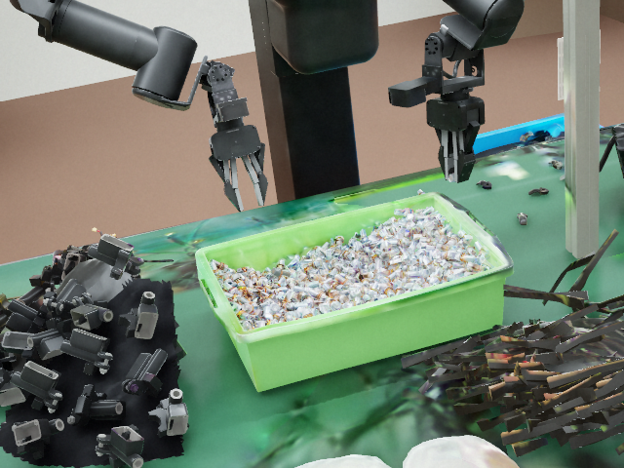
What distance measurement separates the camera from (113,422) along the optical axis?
4.976 feet

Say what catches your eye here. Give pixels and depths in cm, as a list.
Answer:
- green plastic bin [420,312]: 158.8 cm

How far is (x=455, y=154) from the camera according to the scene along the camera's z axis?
1.777 m

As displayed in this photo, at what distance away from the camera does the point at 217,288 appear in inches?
64.37

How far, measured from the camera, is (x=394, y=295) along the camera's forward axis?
5.225 feet

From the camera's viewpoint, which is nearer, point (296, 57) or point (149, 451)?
point (149, 451)

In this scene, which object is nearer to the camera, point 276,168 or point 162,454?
point 162,454

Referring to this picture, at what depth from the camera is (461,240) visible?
1.694 metres

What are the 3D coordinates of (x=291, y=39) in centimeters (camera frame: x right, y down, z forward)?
(-3.8, -35.6, 201.2)

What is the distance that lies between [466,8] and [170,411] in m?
0.742

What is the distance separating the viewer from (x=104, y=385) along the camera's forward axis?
1558 millimetres

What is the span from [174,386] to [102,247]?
0.226 m

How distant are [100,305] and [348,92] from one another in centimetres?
86.3

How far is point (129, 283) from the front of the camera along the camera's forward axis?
163.4cm

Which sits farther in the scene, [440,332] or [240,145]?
[240,145]

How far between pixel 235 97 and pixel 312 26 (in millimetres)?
289

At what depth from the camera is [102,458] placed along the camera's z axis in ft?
4.857

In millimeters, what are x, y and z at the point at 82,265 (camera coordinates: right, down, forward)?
(-353, 49, 1693)
